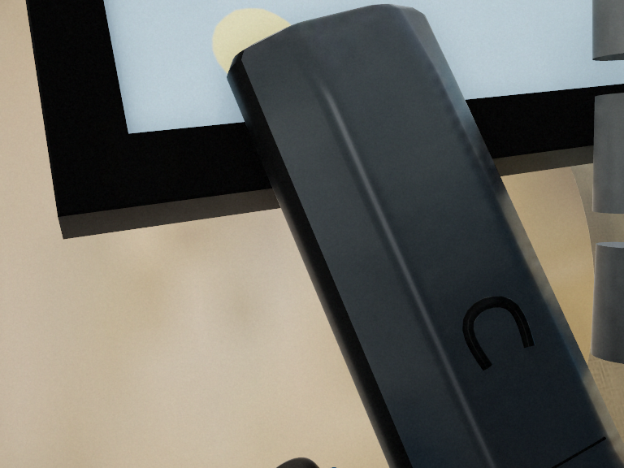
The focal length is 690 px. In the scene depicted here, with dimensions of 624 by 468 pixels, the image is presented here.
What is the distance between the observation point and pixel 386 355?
12.3cm

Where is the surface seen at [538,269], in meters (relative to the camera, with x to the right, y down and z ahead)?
(0.045, 0.007, 0.136)

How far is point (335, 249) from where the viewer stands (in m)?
0.126

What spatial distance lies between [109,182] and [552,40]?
0.116 metres

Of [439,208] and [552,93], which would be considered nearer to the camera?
[439,208]

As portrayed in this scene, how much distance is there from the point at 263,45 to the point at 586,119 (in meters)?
0.082

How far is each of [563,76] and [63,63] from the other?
0.117 m

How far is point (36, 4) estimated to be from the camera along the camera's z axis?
5.42 inches

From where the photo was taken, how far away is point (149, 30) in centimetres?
14.6

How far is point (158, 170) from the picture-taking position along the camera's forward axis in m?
0.132

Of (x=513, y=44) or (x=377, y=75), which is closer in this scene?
(x=377, y=75)

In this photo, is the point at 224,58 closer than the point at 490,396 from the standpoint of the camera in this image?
No

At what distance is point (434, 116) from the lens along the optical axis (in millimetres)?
131

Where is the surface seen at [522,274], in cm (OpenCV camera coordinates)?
(3.9, 0.7, 12.8)

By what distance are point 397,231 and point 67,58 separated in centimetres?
7.3

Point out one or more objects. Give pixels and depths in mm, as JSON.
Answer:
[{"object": "dark rectangular bar", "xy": [457, 352], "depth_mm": 120}]

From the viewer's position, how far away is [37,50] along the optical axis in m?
0.134

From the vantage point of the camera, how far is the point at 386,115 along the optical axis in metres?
0.129
